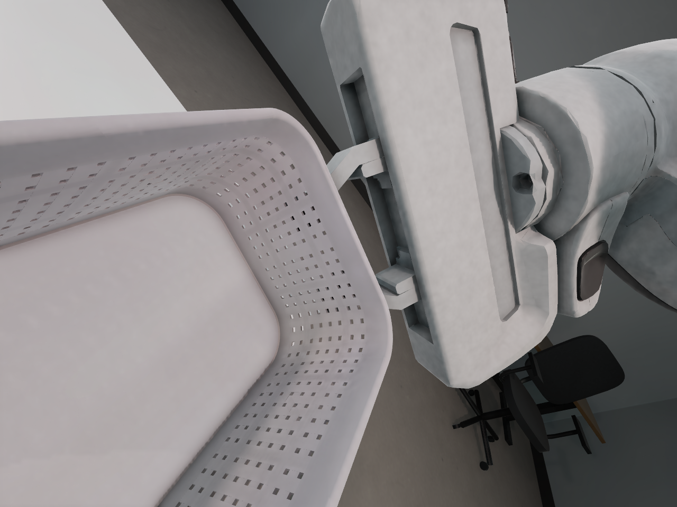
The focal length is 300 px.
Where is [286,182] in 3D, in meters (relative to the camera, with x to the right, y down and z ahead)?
(-0.019, -0.027, 0.111)

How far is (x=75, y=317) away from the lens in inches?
3.22

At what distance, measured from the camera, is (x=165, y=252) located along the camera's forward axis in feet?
0.348

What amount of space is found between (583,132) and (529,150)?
0.78 inches

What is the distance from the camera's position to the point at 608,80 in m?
0.138

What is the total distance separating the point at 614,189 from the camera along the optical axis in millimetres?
138

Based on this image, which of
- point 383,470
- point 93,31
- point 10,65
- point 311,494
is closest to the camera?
point 311,494

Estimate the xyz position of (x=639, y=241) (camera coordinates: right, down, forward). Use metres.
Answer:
(0.171, -0.007, 0.168)

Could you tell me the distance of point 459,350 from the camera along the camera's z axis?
0.152 metres

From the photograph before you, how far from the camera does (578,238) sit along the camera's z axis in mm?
144

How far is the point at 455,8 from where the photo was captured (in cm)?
11.9

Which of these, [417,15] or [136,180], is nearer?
[136,180]

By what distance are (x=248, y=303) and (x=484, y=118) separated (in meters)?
0.136

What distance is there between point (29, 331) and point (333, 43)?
0.143 m

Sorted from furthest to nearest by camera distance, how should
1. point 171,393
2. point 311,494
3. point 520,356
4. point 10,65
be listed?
point 10,65, point 520,356, point 171,393, point 311,494

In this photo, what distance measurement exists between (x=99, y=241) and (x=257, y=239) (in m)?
0.053

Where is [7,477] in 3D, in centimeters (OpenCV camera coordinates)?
(-7.4, 5.0, 6.6)

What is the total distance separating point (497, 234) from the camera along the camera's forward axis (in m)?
0.152

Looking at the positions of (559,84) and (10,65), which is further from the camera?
(10,65)

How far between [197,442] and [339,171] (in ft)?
0.364

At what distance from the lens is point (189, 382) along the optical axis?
103 millimetres

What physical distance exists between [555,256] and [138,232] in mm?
185

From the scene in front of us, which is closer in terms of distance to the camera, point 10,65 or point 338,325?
point 338,325
